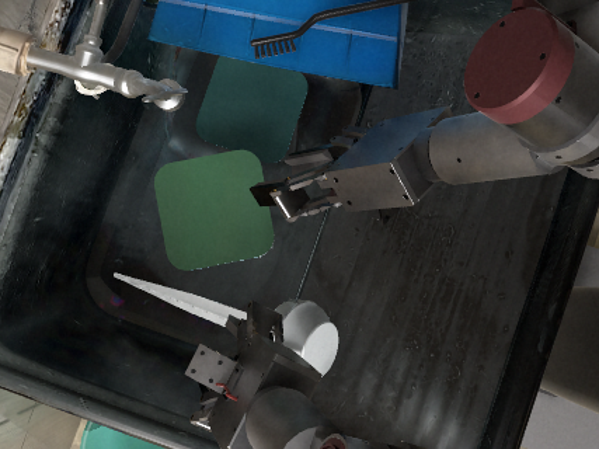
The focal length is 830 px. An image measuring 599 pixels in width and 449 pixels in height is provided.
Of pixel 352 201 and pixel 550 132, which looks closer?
pixel 550 132

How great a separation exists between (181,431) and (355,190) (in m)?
0.325

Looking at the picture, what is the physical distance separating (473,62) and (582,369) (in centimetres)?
67.3

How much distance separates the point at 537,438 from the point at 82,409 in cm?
108.6

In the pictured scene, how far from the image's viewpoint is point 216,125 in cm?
109.3

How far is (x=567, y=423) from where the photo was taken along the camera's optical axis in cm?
163.1

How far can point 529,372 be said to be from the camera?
32.74 inches

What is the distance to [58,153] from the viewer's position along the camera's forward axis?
87.0cm

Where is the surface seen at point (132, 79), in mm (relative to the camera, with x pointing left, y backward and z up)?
(128, -638, 111)

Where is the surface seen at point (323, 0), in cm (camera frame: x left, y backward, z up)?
(-2.3, -78.5, 21.2)

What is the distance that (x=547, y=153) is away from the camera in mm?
490

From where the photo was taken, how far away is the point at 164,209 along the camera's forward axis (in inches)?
38.45

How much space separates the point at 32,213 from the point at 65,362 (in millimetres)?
157

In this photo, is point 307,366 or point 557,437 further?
point 557,437

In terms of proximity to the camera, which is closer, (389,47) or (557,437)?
(389,47)

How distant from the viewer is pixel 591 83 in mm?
461

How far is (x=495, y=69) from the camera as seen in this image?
0.472 meters

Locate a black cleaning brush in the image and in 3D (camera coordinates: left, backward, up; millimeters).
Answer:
(333,14), at (-31, -771, 195)
